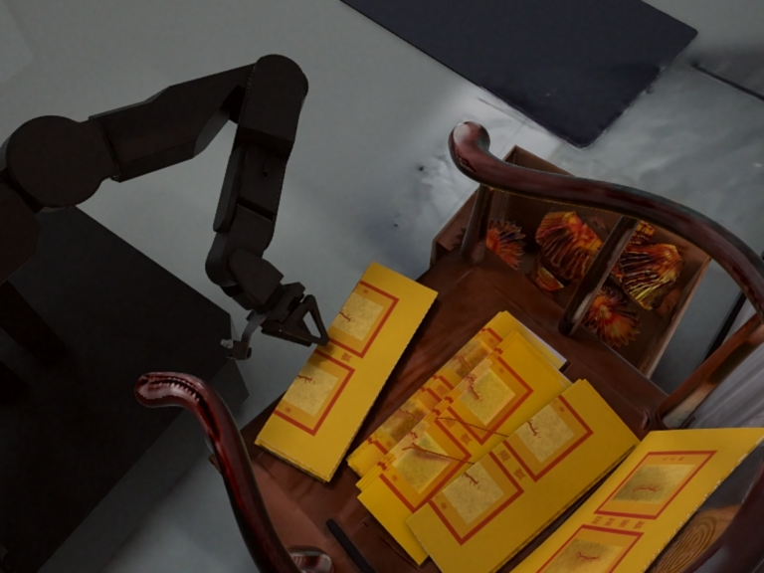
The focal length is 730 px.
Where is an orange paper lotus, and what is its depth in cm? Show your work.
Position in the image: (562, 255)
Opposite edges: (539, 286), (580, 219)
Apparent size = √((580 − 539)² + (286 − 219)²) = 79 px
Physical size ≈ 15.8 cm
Distance from the camera = focal length × physical size / apparent size = 730 × 15.8 / 79 = 146.0 cm
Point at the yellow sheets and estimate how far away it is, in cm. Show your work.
Position in the image: (399, 492)
Opposite edges: (385, 527), (550, 362)
Apparent size = √((550 − 385)² + (527 − 362)²) = 233 px
Physical size ≈ 34.4 cm
Distance from the camera = focal length × physical size / apparent size = 730 × 34.4 / 233 = 107.8 cm
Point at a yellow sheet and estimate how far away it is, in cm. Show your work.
Position in the image: (374, 347)
Opposite edges: (292, 457), (401, 274)
Apparent size = √((401 − 292)² + (457 − 274)²) = 213 px
Physical size ≈ 33.4 cm
Distance from the camera = focal length × physical size / apparent size = 730 × 33.4 / 213 = 114.5 cm
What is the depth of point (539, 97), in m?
1.991
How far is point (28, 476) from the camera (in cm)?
124.3
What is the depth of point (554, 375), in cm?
109.6
